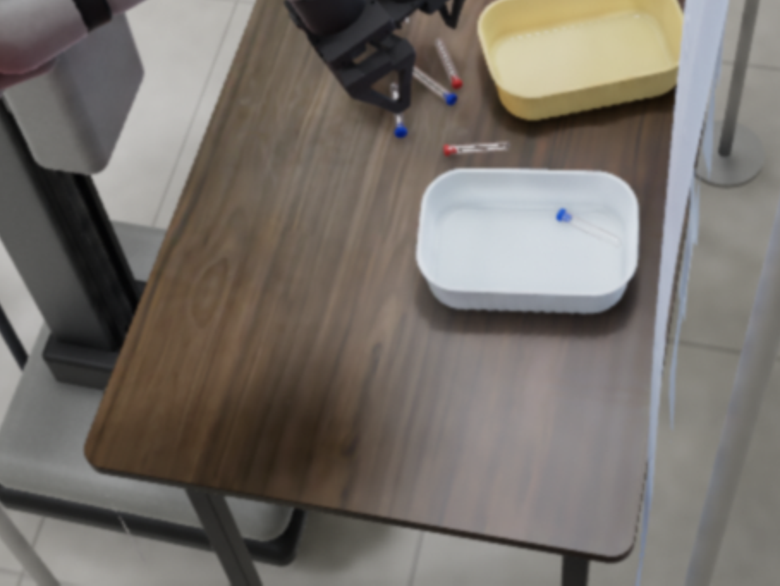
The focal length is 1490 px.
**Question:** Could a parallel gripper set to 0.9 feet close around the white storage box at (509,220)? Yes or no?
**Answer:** yes

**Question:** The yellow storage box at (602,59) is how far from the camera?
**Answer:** 6.1 feet

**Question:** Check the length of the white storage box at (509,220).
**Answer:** 0.8 feet

